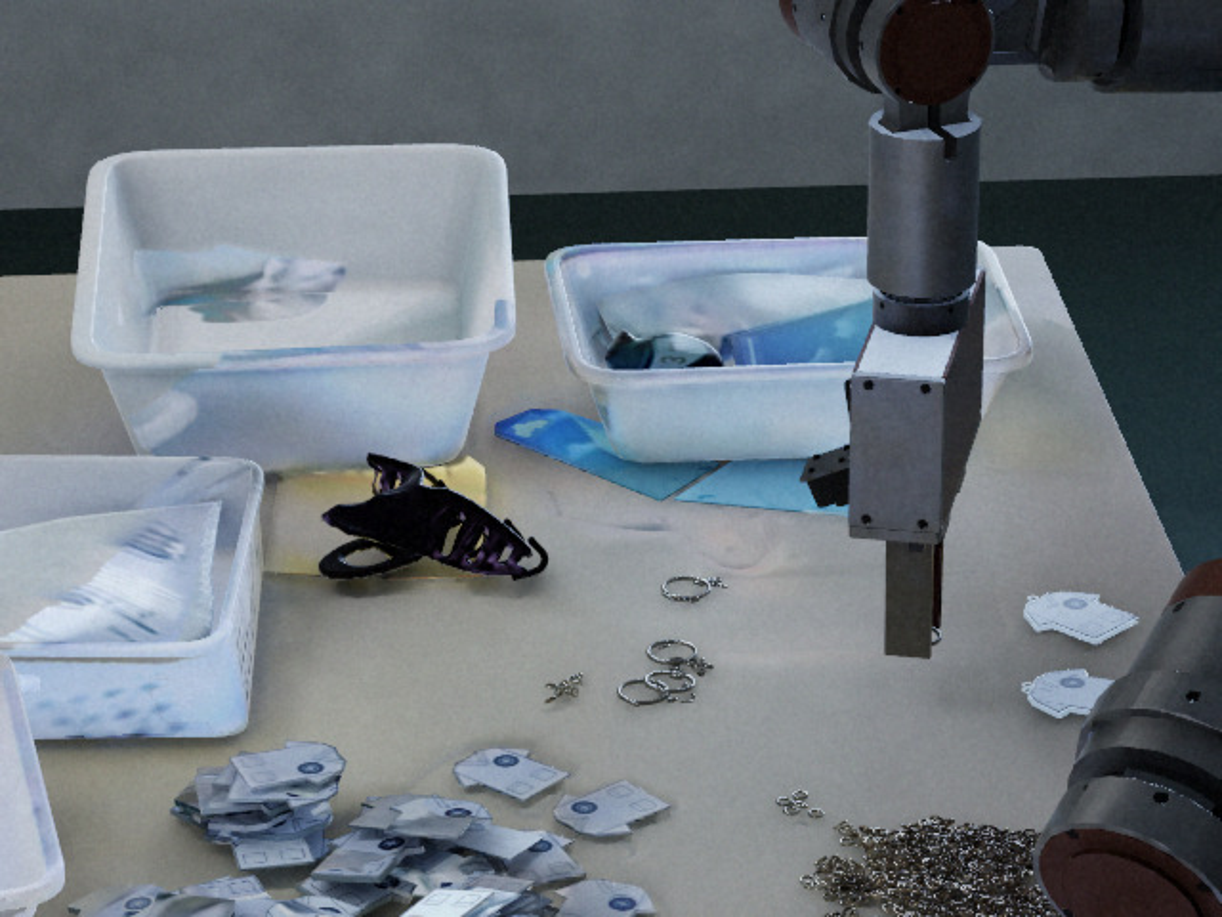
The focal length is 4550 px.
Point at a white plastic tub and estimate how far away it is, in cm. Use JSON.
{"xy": [682, 419], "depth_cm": 248.0}
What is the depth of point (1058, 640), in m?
2.304
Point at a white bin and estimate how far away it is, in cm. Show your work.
Position in the image: (377, 335)
Endpoints: (72, 314), (515, 305)
Size in pixels = sqrt((515 - 72)**2 + (314 - 305)**2) = 443 px
Physical size ~ 24.2 cm
Depth = focal length * physical size / size in pixels = 4550 * 24.2 / 443 = 248.6 cm
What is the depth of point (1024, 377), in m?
2.617
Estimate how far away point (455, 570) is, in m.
2.377
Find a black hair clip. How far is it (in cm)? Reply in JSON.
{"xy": [426, 522], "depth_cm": 236.1}
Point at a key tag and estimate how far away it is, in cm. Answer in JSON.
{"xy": [634, 803], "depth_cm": 213.9}
